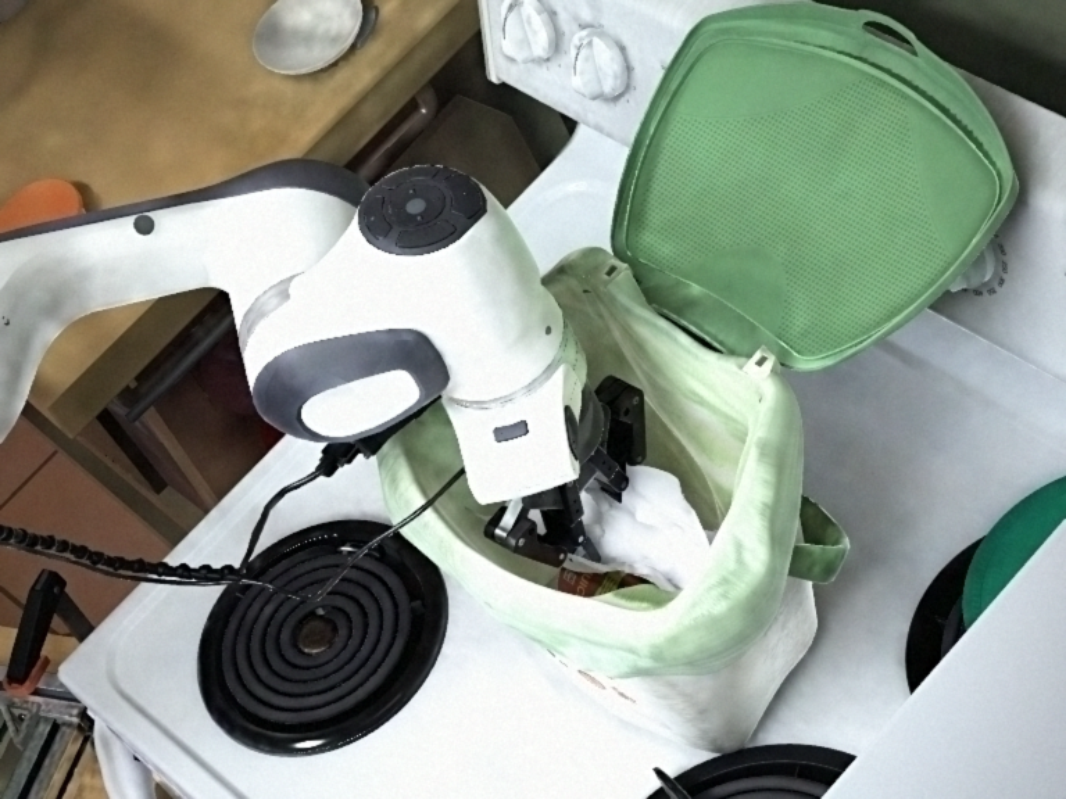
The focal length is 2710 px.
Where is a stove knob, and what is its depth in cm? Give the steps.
Position in the image: (536, 42)
Opposite edges: (502, 31), (553, 31)
Size in the image = 553 - 502 = 51 px
Actual size ≈ 3.7 cm
Distance = focal length · actual size / size in the image = 2710 · 3.7 / 51 = 196.6 cm
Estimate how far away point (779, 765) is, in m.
1.735
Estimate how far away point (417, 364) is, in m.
1.523
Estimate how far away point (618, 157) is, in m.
2.087
